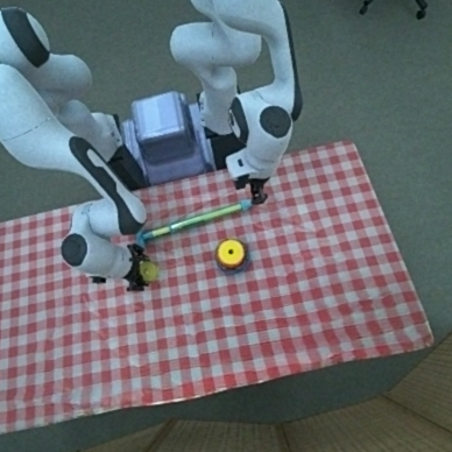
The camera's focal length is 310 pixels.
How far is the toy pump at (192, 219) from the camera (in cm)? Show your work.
True span ≈ 39.3 cm
Opposite edges: (137, 240), (244, 200)
Span in the image = √((244 − 137)² + (240 − 200)²) = 114 px
Distance from the camera = focal length × true span / span in the image = 310 × 39.3 / 114 = 106.9 cm
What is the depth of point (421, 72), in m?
1.978
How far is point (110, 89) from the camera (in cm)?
225.8
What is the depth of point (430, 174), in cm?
176.6
